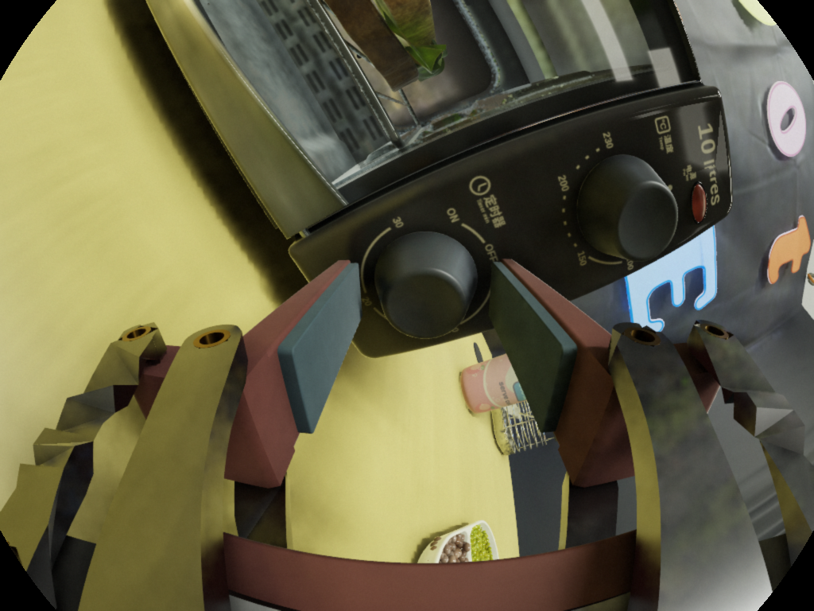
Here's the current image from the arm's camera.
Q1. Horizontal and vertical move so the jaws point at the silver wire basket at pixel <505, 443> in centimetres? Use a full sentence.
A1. Depth aside, aligning with the silver wire basket needs a move of 13.9 cm right and 33.6 cm down.

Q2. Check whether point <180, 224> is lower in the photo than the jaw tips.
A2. No.

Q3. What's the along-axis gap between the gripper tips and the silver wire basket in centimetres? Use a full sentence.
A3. To be level with the silver wire basket, the gripper must still advance 25.1 cm.

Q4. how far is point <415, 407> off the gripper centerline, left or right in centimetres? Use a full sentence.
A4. To be in line with point <415, 407>, the fingertips should slide 0.4 cm left.

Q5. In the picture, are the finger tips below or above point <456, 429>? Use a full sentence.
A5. In the picture, the finger tips are above point <456, 429>.

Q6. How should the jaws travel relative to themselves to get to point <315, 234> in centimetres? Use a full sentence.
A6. Getting the fingertips onto point <315, 234> requires moving 3.9 cm left, 1.8 cm up and 0.7 cm forward.

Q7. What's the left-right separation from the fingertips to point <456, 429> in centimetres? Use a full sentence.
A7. The off-center distance of point <456, 429> from the gripper centerline is 3.8 cm right.

